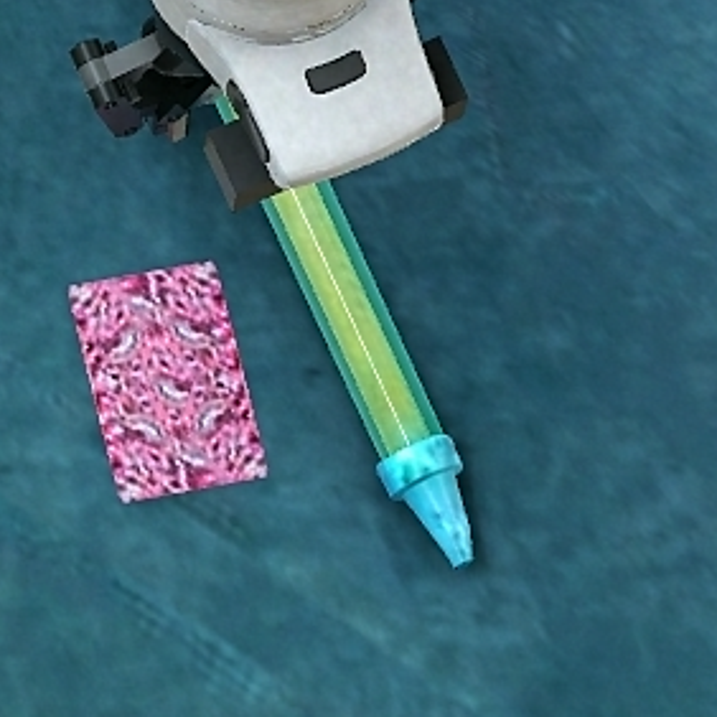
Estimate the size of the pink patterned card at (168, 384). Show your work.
Real size: about 8.7 cm
Edge pixels: (141, 274), (195, 490)
Apparent size = sqrt((195 - 141)^2 + (490 - 274)^2) = 223 px
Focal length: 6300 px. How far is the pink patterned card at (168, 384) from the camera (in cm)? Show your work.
Distance from the camera = focal length * real size / apparent size = 6300 * 8.7 / 223 = 245.8 cm
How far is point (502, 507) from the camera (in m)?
2.39
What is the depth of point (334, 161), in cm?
219.6
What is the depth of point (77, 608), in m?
2.37
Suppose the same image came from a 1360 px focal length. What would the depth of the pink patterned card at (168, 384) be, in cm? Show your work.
Distance from the camera = focal length * real size / apparent size = 1360 * 8.7 / 223 = 53.1 cm
